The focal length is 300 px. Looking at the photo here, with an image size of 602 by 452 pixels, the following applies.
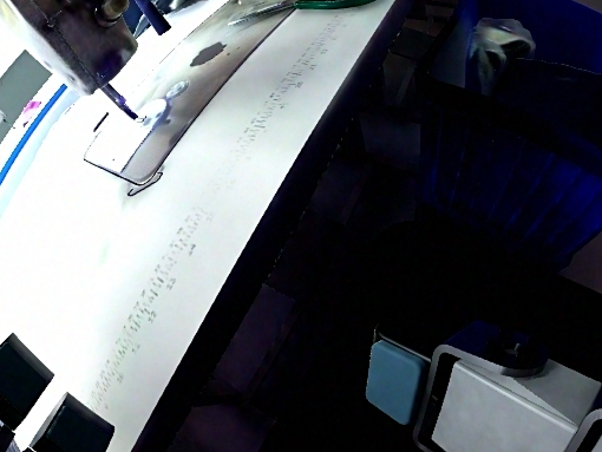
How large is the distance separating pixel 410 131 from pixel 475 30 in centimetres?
60.2

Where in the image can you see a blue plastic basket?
[554,175]

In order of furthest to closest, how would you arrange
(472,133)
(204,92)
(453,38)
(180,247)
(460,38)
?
1. (460,38)
2. (453,38)
3. (472,133)
4. (204,92)
5. (180,247)

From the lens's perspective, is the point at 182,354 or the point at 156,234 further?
the point at 156,234

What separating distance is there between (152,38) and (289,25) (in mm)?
345

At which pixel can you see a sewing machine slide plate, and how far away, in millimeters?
[125, 143], 271 millimeters

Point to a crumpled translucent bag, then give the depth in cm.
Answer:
(502, 39), 46.6 cm

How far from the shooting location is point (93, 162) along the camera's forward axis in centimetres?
28.3

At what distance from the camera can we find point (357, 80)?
0.749ft

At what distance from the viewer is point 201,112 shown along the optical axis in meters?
0.247

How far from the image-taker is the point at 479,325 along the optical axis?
0.066m

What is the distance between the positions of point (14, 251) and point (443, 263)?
0.685 meters

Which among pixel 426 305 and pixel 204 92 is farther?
pixel 426 305

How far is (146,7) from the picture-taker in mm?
376

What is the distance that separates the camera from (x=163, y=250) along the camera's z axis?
18.7 cm

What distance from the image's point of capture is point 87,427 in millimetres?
71

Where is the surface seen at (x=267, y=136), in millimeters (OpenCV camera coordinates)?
(-24, -64, 205)

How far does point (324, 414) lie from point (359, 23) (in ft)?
1.768

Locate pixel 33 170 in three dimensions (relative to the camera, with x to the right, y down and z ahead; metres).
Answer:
(-0.489, -0.106, 0.380)

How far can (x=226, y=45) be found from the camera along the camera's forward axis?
303 mm
